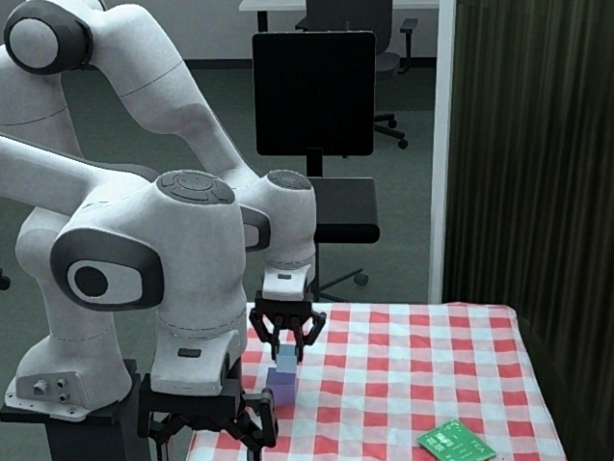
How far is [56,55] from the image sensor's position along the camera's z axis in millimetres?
1091

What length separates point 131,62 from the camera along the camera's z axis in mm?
1137

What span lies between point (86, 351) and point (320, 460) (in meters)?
0.44

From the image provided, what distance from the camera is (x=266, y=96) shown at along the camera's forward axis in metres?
2.92

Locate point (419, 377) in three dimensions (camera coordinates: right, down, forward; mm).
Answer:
(209, 272, 1502)

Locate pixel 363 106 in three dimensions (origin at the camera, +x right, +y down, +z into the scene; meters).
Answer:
(0.205, -0.447, 2.920)

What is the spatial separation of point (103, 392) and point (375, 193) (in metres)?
1.66

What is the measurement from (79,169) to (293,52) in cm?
211.1

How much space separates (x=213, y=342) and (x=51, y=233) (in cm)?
55.6

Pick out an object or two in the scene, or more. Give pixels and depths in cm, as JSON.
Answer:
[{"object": "green flat packet", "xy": [453, 442], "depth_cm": 133.3}, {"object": "light blue cube", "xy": [290, 363], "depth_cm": 139.6}]

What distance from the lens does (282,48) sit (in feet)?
9.32

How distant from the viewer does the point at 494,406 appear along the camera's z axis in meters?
1.43

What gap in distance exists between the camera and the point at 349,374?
4.977ft

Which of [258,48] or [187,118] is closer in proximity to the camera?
[187,118]

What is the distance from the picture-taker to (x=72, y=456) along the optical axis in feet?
4.77

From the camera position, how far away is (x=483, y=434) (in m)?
1.36

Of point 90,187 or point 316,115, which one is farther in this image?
point 316,115

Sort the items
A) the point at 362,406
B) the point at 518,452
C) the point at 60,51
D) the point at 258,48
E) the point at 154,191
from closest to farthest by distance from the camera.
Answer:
the point at 154,191 → the point at 60,51 → the point at 518,452 → the point at 362,406 → the point at 258,48
